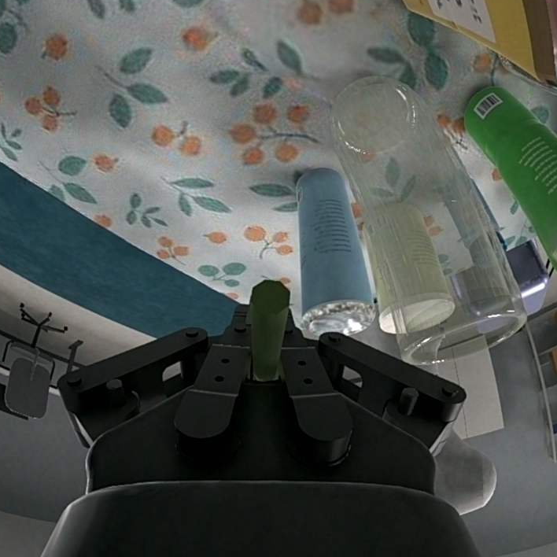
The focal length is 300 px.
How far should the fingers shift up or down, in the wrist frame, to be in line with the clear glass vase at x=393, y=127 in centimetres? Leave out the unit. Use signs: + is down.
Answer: -10.4
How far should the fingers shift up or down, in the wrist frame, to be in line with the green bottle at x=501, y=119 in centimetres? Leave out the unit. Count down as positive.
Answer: -13.1
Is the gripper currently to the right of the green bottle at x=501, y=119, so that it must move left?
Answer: no
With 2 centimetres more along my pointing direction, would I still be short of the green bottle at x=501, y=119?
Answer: yes
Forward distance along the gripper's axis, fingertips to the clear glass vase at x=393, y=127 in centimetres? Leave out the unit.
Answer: 2.4
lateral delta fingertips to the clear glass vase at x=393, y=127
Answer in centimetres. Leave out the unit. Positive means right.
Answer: +7.7
